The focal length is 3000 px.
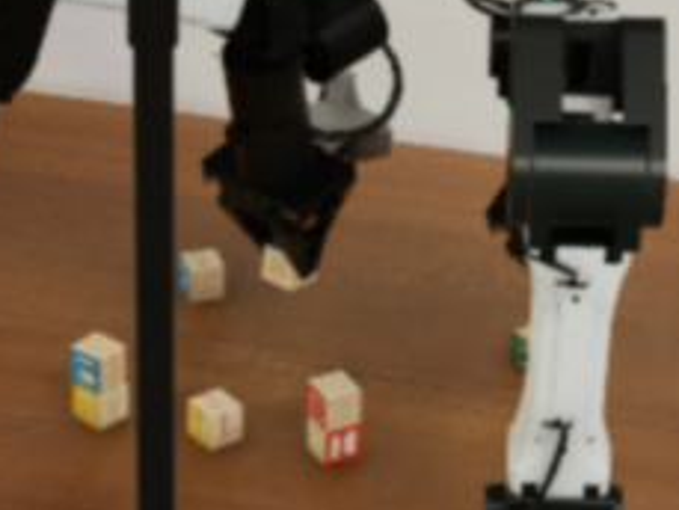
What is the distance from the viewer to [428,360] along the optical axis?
2.358 metres

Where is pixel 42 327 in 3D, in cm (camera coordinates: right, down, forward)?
(-23.4, 5.8, 238.4)

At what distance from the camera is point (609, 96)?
70.59 inches

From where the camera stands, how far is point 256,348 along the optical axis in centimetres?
236.6

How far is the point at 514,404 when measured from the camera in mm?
2304

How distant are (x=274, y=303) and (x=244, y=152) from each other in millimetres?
263

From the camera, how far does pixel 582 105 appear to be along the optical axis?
1791 mm

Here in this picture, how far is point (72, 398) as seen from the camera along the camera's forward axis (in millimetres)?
2294

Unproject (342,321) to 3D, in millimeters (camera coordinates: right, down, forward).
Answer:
(2, 53, 2405)

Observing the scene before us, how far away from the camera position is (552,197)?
1.741 m

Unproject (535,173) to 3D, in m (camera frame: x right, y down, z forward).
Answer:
(0.113, -0.047, 1.737)

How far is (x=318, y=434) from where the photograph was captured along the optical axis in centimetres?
221.7

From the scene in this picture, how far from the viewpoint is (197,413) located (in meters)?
2.235

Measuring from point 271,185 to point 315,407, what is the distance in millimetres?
167
